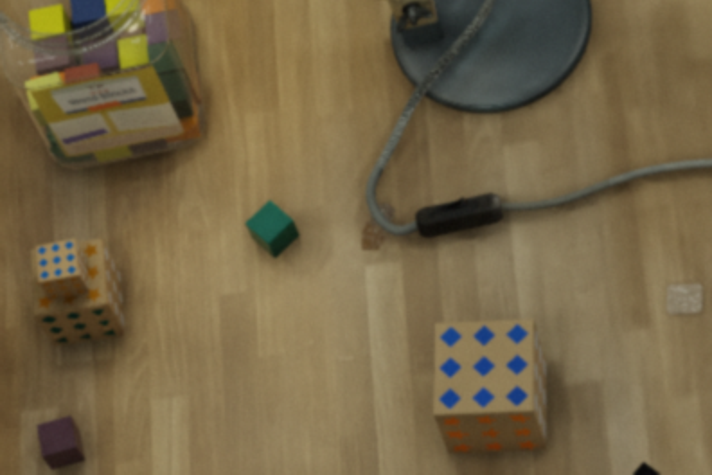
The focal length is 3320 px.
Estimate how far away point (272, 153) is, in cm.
244.2
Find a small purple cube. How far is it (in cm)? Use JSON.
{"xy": [63, 452], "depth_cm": 233.2}
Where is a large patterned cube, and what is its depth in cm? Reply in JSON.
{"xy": [497, 402], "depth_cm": 224.8}
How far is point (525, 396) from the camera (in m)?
2.25
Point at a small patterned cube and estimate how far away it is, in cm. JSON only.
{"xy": [67, 279], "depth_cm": 232.8}
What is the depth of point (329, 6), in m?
2.49
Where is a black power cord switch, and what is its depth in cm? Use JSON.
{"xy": [430, 222], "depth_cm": 237.3}
